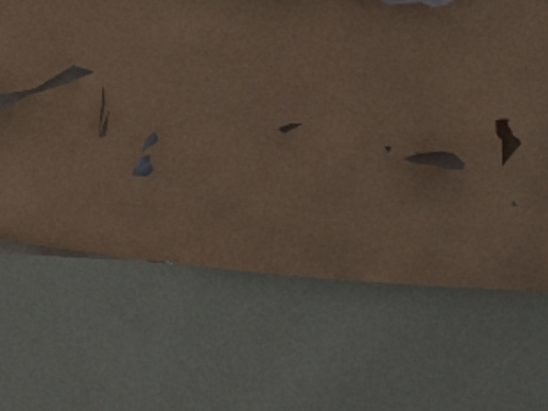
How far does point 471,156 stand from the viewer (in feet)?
0.77

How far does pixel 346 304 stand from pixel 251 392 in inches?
1.37

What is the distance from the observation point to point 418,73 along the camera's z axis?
8.37 inches

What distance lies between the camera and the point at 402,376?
293 mm

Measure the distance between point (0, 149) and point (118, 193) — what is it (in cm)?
2.7

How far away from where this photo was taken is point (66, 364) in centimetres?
26.7

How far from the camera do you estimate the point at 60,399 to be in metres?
0.27

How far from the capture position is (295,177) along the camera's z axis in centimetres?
23.1

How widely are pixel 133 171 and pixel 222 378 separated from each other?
7.4 centimetres

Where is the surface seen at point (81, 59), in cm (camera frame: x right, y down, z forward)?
(-3.5, -2.7, 20.0)

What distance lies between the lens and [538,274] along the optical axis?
27.0 centimetres

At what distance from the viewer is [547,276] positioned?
27.1 centimetres

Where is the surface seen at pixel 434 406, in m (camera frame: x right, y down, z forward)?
(0.040, 0.052, 0.304)

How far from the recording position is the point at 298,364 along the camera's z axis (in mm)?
282

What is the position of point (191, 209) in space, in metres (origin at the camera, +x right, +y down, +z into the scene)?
(-0.018, 0.001, 0.237)
